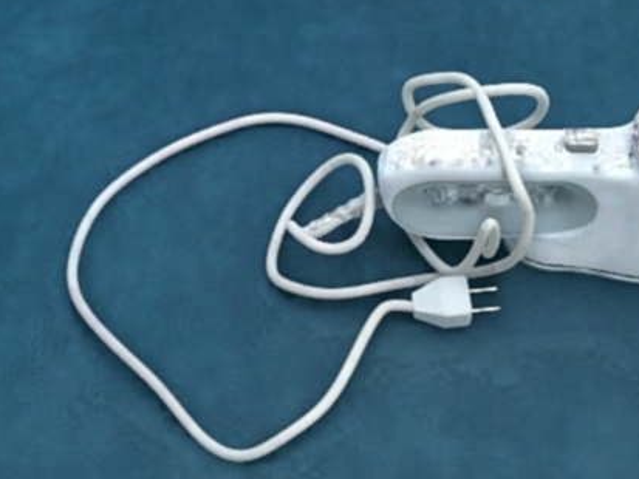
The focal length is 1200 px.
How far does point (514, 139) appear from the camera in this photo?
2.087ft

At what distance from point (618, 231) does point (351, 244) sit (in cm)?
14.7

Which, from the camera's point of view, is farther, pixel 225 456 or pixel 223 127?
pixel 223 127

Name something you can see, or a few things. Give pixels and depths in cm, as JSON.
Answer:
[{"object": "white garment steamer", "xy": [451, 306], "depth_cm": 66.8}]

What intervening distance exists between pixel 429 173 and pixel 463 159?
0.063ft

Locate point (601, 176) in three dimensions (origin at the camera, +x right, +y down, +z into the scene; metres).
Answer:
(0.149, -0.033, 0.633)

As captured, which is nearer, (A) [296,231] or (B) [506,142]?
(B) [506,142]

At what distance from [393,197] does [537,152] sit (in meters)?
0.080

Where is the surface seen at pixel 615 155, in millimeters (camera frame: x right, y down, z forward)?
(156, -45, 633)

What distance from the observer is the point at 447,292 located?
0.673 metres

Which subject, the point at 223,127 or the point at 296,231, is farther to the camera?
the point at 223,127

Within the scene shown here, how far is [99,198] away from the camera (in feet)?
2.410

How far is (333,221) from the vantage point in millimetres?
677

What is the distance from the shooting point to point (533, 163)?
0.630m

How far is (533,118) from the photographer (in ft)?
2.245

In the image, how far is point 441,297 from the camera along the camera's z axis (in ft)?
2.203

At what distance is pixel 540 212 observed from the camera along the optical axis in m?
0.671

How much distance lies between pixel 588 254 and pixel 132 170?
0.282 metres
